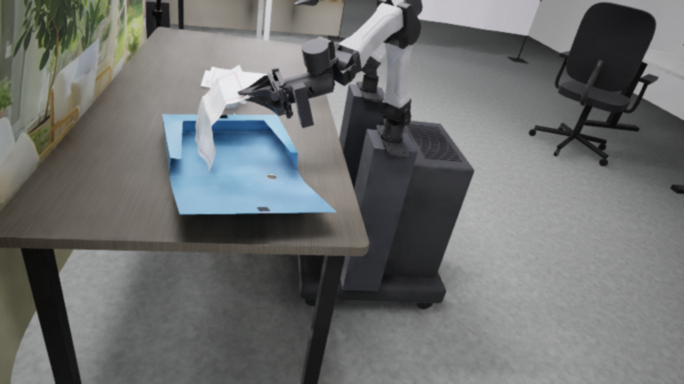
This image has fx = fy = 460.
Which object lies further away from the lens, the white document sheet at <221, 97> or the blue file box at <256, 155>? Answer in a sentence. I think the blue file box.
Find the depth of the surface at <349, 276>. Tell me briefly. Looks like 1.68 meters.
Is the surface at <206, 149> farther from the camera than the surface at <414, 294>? no
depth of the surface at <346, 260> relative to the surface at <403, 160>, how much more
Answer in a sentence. The surface at <346, 260> is 0.23 meters farther back.
